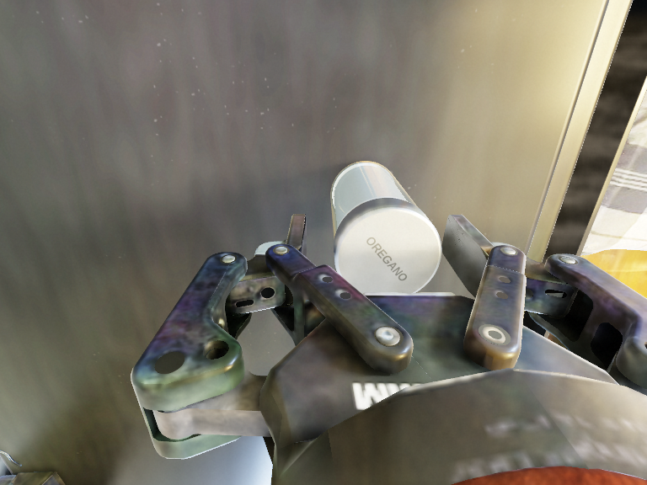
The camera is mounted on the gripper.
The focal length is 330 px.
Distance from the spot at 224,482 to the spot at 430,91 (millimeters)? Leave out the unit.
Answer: 424
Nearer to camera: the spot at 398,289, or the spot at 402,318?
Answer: spot at 402,318
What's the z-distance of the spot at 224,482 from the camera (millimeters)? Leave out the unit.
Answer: 362
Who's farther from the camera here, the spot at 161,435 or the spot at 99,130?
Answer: spot at 99,130
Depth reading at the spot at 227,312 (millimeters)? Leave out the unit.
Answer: 121
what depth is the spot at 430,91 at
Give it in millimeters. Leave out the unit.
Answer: 194
